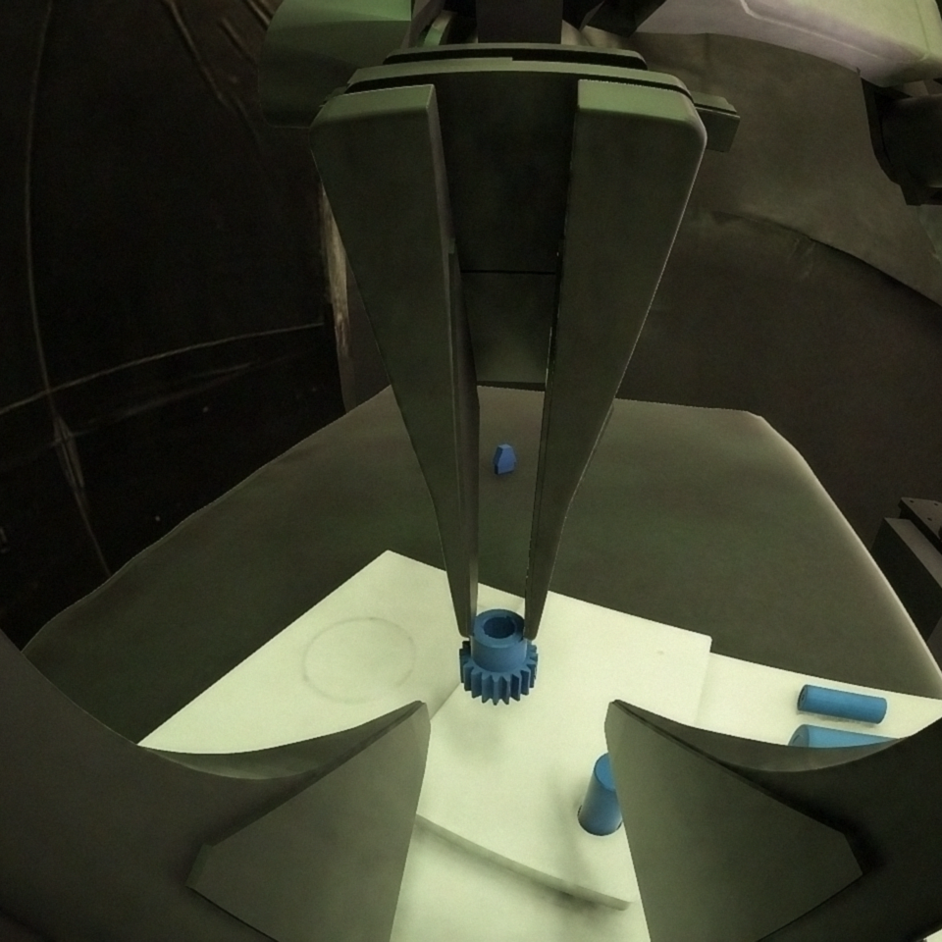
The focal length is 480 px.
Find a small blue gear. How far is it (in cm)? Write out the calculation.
Location: (500, 632)
Endpoints: (459, 656), (537, 656)
Apparent size = 537 - 459 = 78 px
Real size: about 2.1 cm
Distance from the camera = focal length * real size / apparent size = 480 * 2.1 / 78 = 12.9 cm
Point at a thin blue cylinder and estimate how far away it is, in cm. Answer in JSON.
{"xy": [816, 696], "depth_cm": 18.7}
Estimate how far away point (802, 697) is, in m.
0.194
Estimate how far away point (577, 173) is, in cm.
6.5
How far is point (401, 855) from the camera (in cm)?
7.5
